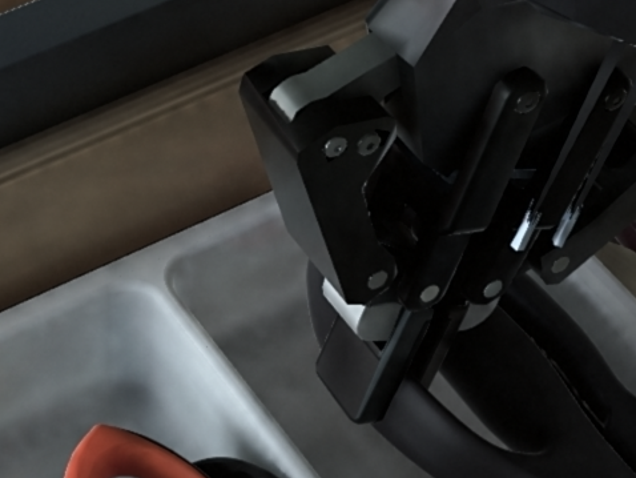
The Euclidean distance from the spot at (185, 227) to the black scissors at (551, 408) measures 123 mm.
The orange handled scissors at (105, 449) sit 549 mm from the camera.
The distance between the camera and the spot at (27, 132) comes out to 579 mm.
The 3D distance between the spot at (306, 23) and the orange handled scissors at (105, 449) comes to 134 mm.
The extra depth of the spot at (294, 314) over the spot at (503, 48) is 165 mm.
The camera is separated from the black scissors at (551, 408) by 552 mm.
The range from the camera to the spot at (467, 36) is 469 mm.
